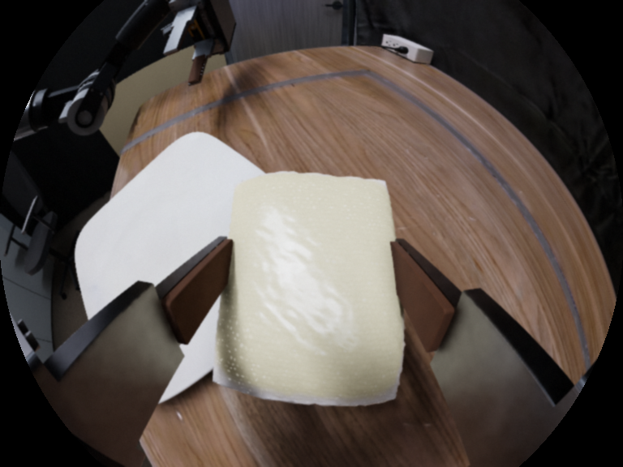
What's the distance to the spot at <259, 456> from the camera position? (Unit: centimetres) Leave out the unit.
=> 8.6
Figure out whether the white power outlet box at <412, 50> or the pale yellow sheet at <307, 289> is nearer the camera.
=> pale yellow sheet
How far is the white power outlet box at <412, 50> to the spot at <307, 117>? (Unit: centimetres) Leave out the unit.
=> 42.9
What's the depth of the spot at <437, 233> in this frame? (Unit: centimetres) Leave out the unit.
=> 16.1
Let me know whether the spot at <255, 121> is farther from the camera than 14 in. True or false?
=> false
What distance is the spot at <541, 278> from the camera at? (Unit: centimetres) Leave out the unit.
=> 13.4
